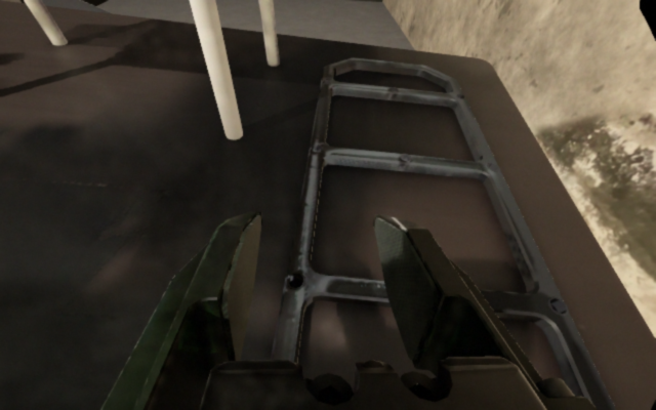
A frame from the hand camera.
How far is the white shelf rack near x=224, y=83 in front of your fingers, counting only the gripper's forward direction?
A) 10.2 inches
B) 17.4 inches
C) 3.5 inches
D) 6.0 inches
D) 6.0 inches

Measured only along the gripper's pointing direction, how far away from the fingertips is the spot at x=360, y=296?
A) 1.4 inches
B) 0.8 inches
B) 0.8 inches

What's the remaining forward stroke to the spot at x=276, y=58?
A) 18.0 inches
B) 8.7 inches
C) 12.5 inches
C) 12.5 inches

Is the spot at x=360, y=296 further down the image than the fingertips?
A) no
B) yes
B) yes

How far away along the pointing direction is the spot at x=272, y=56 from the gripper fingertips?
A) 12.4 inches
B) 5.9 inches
A) 12.4 inches

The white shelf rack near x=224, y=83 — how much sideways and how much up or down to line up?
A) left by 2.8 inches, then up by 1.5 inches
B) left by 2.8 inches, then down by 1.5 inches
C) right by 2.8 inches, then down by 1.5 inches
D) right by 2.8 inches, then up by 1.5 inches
A) left by 2.8 inches, then up by 1.5 inches

